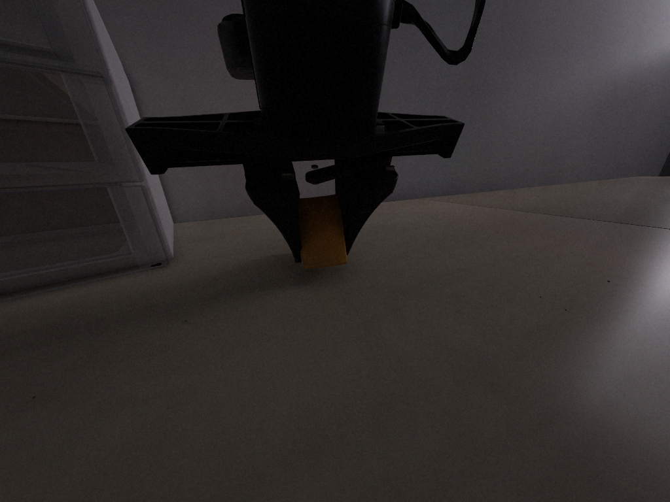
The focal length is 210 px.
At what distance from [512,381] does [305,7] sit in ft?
0.46

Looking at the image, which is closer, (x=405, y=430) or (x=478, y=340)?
(x=405, y=430)

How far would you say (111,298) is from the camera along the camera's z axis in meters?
0.14

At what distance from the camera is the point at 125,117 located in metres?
0.17

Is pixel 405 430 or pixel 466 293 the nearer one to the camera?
pixel 405 430

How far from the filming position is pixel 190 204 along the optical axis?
0.39 m

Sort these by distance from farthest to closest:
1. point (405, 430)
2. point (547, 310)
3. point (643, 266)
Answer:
point (643, 266), point (547, 310), point (405, 430)

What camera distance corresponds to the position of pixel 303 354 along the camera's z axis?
91 millimetres

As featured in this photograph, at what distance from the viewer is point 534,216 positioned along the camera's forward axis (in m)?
0.31

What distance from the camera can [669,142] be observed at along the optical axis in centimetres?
100.7

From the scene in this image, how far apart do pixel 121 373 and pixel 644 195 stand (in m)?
0.88

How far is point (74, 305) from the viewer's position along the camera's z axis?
13.6 cm

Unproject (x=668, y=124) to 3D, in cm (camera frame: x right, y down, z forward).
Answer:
(151.8, -57.6, 94.9)

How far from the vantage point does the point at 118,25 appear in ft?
0.96

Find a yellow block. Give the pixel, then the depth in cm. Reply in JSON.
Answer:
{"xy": [327, 224], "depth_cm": 14.8}

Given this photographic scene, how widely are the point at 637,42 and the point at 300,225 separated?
4.473ft

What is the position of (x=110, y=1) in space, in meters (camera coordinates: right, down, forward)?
(-0.307, -0.341, 0.285)

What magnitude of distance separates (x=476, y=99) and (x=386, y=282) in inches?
26.10
